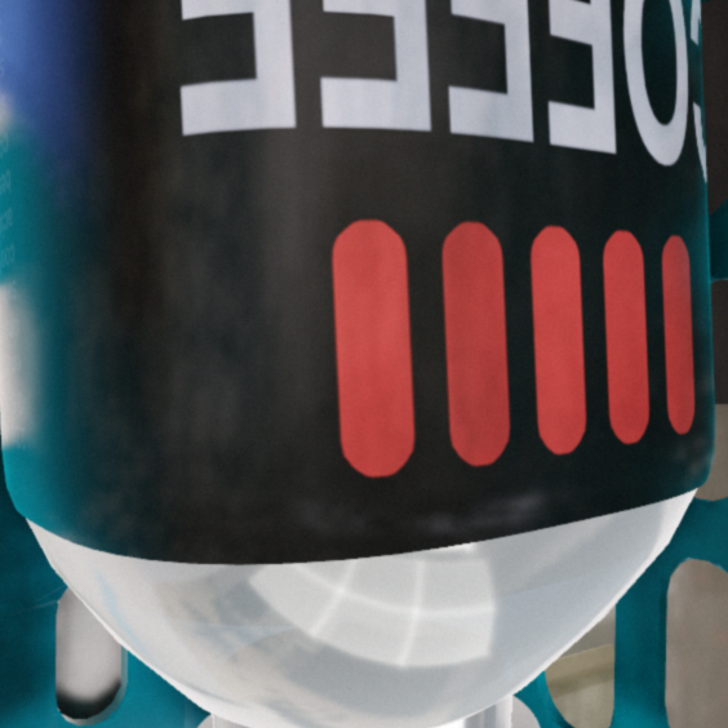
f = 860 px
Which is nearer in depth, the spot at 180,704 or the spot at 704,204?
the spot at 704,204
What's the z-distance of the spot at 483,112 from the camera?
61 mm
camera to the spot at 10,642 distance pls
107 mm
